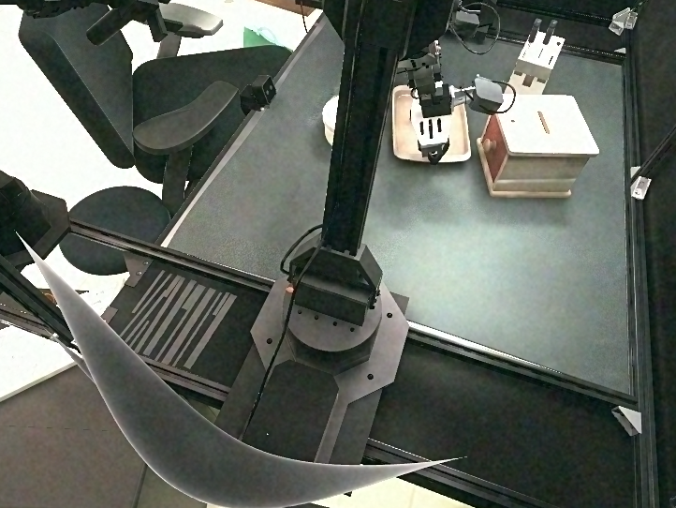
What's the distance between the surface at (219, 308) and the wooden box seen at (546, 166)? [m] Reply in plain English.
A straight line from the surface at (219, 308) to the wooden box seen at (546, 166) would be 0.586 m long.
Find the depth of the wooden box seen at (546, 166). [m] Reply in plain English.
Relative to the camera, the wooden box seen at (546, 166) sits at a depth of 0.746 m.
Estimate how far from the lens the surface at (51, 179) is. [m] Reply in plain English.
The z-distance from the camera to the surface at (51, 179) is 1.820 m.
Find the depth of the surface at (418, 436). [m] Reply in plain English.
The surface at (418, 436) sits 0.573 m from the camera.
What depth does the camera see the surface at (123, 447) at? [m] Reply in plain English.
The surface at (123, 447) is at a depth of 0.794 m.
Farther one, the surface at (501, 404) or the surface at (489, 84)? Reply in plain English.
When the surface at (501, 404) and the surface at (489, 84) are compared by camera distance, the farther is the surface at (489, 84).
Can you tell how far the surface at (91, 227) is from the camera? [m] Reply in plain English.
Seen from the camera, the surface at (91, 227) lies at a depth of 0.724 m.
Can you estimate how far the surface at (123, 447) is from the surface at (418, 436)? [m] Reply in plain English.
The distance separating the surface at (418, 436) and the surface at (123, 447) is roughly 0.547 m.
